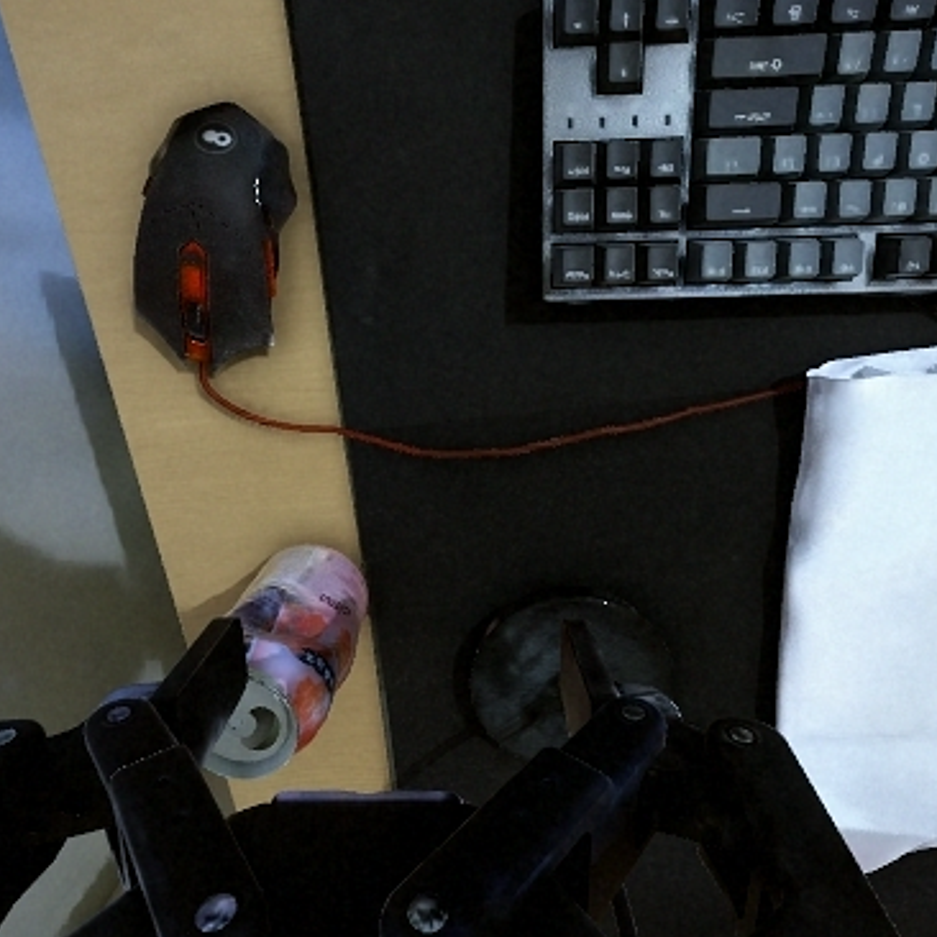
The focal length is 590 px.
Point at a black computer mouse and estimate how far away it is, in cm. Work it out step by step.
Pixel: (226, 285)
Opposite edges: (192, 360), (235, 102)
Apparent size = sqrt((235 - 192)**2 + (360 - 102)**2) = 262 px
Real size ~ 12.2 cm
Depth = focal length * real size / apparent size = 590 * 12.2 / 262 = 27.5 cm
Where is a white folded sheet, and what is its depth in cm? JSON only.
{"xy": [892, 436], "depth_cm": 29.0}
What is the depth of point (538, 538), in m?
0.34
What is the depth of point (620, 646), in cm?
33.7
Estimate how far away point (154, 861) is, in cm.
7.8
